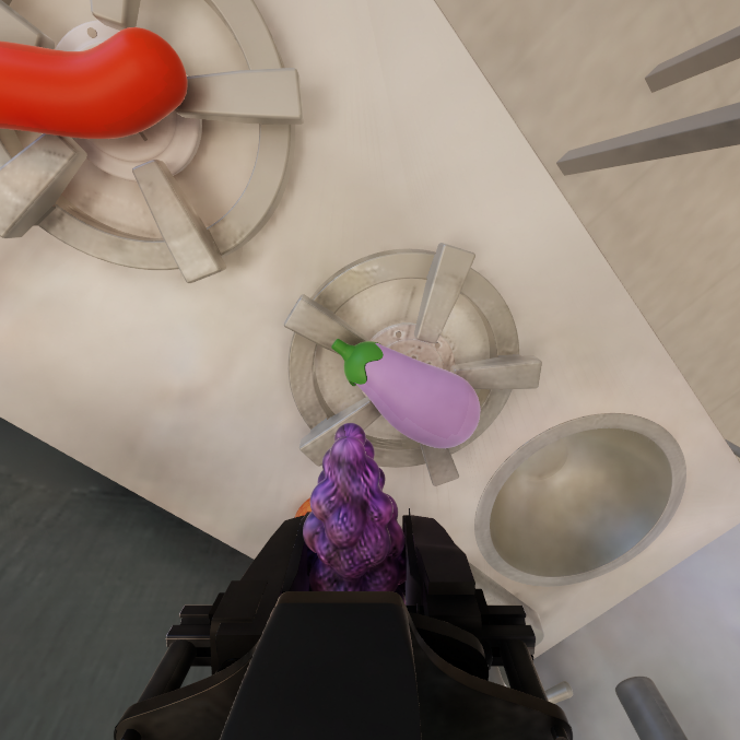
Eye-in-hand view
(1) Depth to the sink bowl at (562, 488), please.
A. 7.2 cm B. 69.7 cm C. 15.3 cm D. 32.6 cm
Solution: D.
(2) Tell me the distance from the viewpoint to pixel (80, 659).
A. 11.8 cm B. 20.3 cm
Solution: B.
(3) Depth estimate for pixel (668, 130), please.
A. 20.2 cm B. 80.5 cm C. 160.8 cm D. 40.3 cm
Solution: D.
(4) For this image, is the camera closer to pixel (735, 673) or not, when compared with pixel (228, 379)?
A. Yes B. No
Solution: B.
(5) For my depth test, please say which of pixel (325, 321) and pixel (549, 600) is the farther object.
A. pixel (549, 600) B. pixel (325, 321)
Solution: A.
